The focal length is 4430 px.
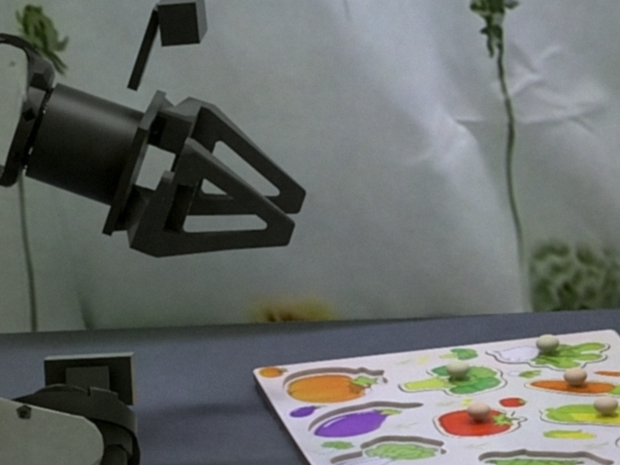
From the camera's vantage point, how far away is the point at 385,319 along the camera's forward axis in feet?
9.178

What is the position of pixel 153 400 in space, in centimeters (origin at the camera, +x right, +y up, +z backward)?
(-9.4, -10.1, -265.1)

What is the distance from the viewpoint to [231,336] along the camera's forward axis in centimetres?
278.4

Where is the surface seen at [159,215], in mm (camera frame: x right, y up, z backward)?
(-84, 10, -2468)

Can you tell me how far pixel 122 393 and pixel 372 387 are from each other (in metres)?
0.504

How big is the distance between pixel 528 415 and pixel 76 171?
0.967ft

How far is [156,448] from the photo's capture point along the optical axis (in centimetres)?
255.4

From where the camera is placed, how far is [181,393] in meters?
2.662

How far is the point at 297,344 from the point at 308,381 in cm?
10.6

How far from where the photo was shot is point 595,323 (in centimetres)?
275.4

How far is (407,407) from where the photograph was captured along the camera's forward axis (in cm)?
258.5

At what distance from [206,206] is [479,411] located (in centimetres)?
20.4

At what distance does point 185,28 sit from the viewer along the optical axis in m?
2.490

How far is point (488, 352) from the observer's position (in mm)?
2671

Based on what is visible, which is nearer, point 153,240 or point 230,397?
point 153,240

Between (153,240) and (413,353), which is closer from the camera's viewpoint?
(153,240)

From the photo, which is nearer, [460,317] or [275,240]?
[275,240]

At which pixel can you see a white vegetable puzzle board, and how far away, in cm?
[325, 422], 256.9 cm
